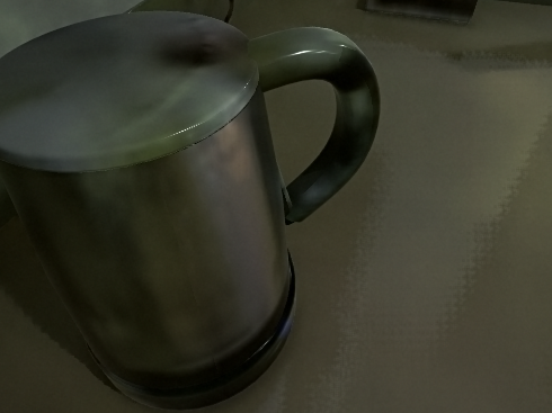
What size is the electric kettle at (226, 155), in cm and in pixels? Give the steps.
Actual size ≈ 17.4 cm
Edges: (36, 254), (377, 77)
Size in the image = √((377 - 36)² + (254 - 77)²) = 384 px
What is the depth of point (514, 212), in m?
0.372
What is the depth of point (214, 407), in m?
0.261
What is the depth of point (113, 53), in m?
0.177
